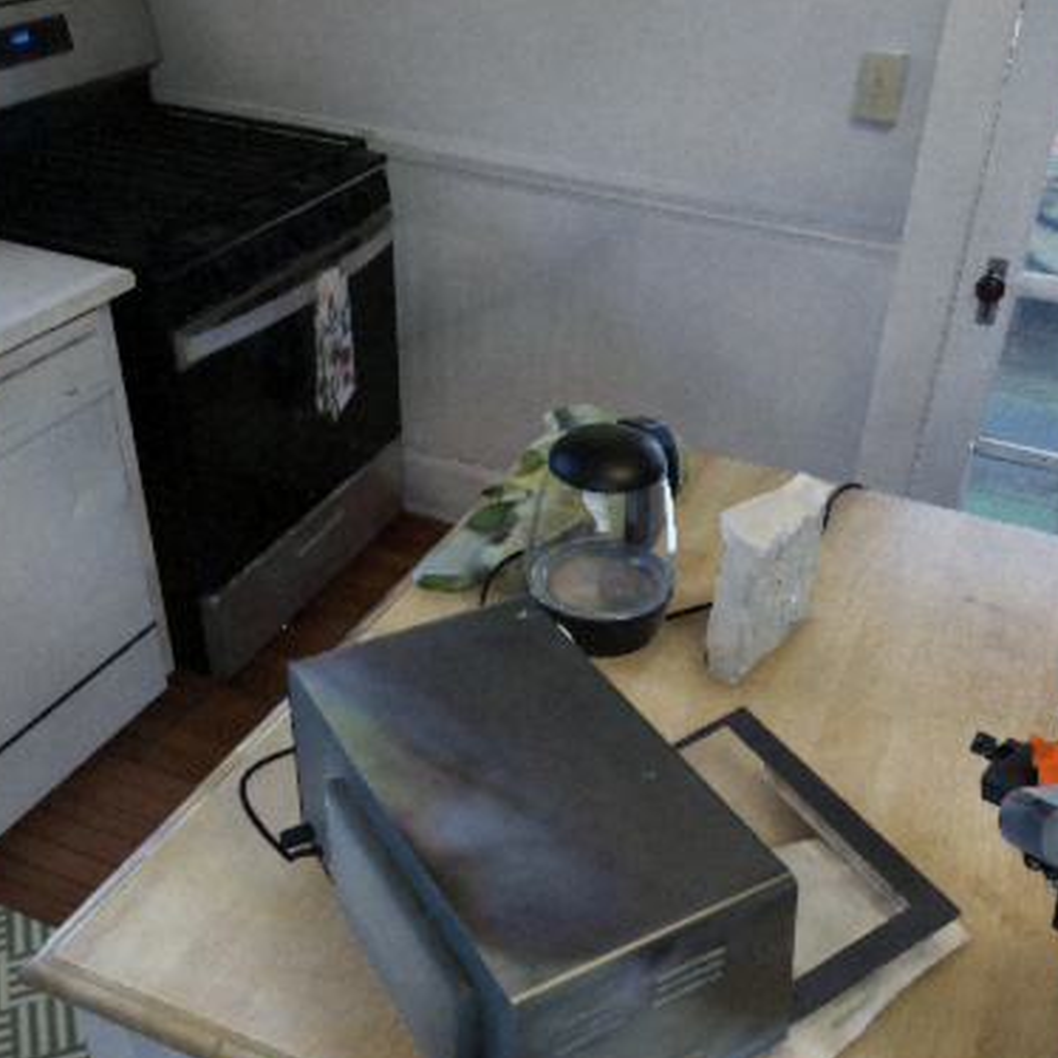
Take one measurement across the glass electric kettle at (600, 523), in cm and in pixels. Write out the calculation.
Actual span ≈ 23.0 cm
Opposite edges: (597, 650), (604, 422)
Span in the image = √((604 − 597)² + (650 − 422)²) = 228 px
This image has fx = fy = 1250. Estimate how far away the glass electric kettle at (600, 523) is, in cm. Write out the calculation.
Depth = focal length × actual span / span in the image = 1250 × 23.0 / 228 = 126.1 cm
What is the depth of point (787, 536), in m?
1.180
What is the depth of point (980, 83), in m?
2.200
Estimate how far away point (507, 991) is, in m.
0.706
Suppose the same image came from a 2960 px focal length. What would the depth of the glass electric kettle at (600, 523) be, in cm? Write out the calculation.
Depth = focal length × actual span / span in the image = 2960 × 23.0 / 228 = 298.6 cm
